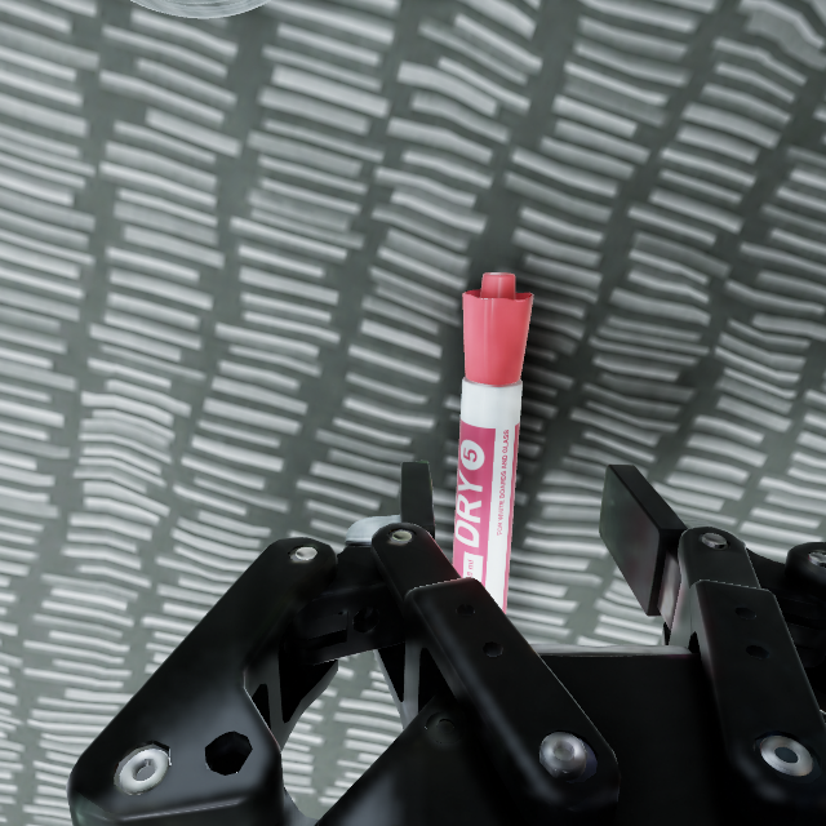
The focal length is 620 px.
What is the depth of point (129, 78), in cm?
15.3
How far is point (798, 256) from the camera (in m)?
0.173
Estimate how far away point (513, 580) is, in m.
0.205
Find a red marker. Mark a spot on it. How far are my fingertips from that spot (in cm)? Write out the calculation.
Where the fingertips would meet: pixel (512, 490), depth ~ 17.1 cm
Red marker: pixel (494, 416), depth ~ 16.7 cm
Ahead = object depth - fingertip depth = 16.7 - 17.1 = -0.4 cm
Right of the fingertips ~ -0.5 cm
Down from the fingertips ~ -2.1 cm
Straight-line distance = sqrt(ahead**2 + right**2 + down**2) = sqrt((-0.4)**2 + (-0.5)**2 + (-2.1)**2) = 2.2 cm
